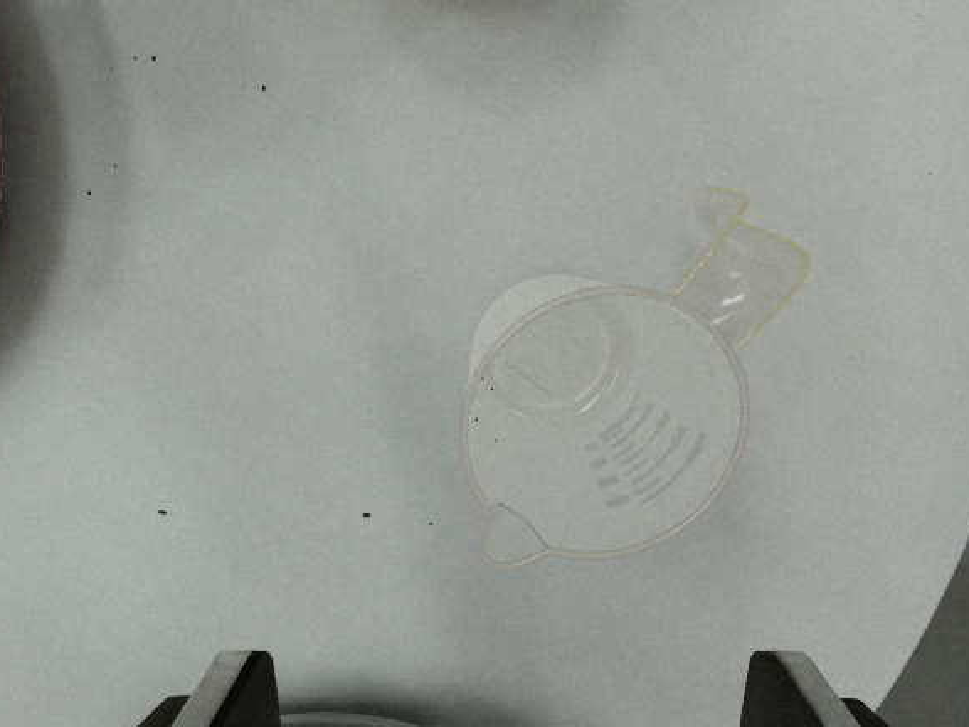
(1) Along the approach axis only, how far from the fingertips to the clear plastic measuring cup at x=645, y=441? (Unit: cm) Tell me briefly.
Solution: That'd be 11.9 cm.
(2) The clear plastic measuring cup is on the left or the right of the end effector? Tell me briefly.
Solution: Looks like right.
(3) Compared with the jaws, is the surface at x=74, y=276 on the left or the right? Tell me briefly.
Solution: Left, as far as I can tell.
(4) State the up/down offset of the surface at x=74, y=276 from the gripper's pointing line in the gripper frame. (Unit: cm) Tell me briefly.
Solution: Go 4.5 cm up.
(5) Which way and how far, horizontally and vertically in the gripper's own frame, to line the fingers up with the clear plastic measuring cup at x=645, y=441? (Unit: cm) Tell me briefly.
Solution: It's 5.4 cm to the right and 1.3 cm down.
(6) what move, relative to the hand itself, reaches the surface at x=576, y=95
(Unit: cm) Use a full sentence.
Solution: Head 2.9 cm to the right, 11.2 cm up and 15.6 cm forward.
